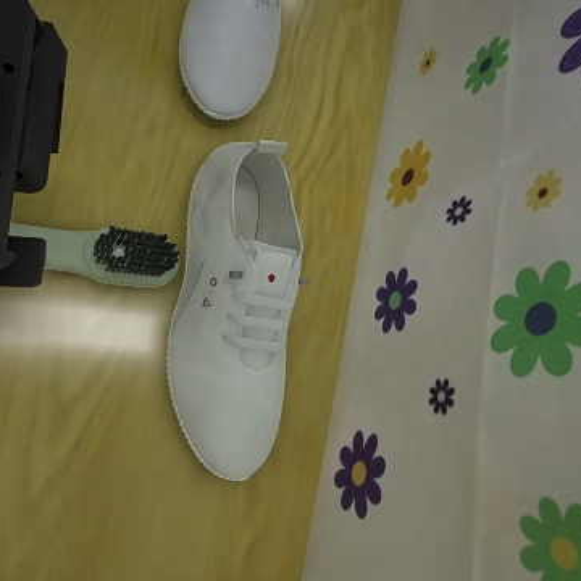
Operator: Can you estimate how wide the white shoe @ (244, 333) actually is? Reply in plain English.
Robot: The white shoe @ (244, 333) has a width of 9.0cm.
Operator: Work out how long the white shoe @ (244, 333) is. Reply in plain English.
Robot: Along its longest axis, the white shoe @ (244, 333) measures 24.7cm.
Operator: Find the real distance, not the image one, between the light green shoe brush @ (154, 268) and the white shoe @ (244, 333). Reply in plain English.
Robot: A string stretched from the light green shoe brush @ (154, 268) to the white shoe @ (244, 333) would measure 7.8cm.
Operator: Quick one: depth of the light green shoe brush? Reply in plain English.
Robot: The distance between the camera and the light green shoe brush comes out to 31.8cm.
